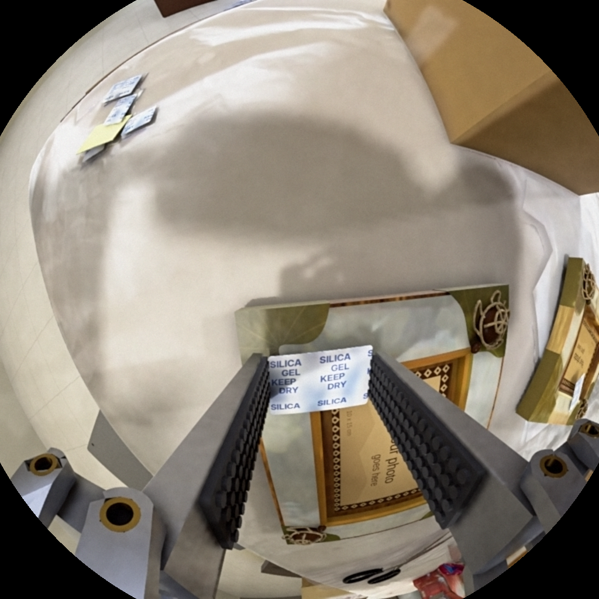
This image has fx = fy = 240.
the silica gel packet at (x=327, y=375)/point (x=444, y=249) closer to camera: the silica gel packet at (x=327, y=375)
point (x=223, y=185) camera range: 12.5 centimetres
depth order point (x=196, y=537) vs point (x=263, y=110) - farther: point (x=263, y=110)
